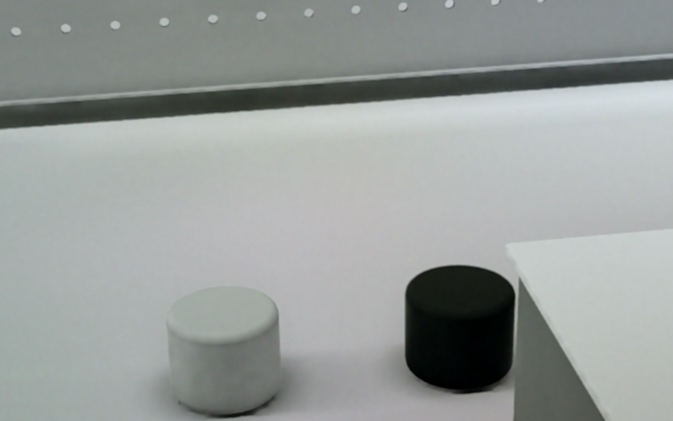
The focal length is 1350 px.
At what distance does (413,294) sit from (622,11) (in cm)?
33.4

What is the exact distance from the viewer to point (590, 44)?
30.00 inches

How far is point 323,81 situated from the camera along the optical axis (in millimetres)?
743

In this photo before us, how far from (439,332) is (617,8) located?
0.342 meters

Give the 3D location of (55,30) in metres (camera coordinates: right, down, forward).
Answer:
(-0.148, -0.095, 0.713)

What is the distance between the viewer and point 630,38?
764 millimetres

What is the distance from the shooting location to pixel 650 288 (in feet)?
0.661

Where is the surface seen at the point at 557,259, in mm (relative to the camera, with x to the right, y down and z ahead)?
(34, 8, 211)

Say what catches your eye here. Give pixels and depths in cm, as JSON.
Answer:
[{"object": "small white cylinder", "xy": [234, 373], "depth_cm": 46.6}, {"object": "small black cylinder", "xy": [452, 302], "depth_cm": 47.8}]

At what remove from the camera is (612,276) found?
8.07 inches

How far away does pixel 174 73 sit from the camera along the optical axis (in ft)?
2.402

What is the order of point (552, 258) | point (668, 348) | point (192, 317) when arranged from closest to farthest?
point (668, 348) < point (552, 258) < point (192, 317)

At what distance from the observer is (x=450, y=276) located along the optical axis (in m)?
0.496

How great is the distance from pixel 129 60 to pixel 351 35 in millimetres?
121

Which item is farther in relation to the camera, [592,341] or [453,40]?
[453,40]

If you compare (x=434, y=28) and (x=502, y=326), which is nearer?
(x=502, y=326)

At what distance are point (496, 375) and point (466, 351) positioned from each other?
0.017m

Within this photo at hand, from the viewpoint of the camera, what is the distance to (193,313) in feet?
1.559
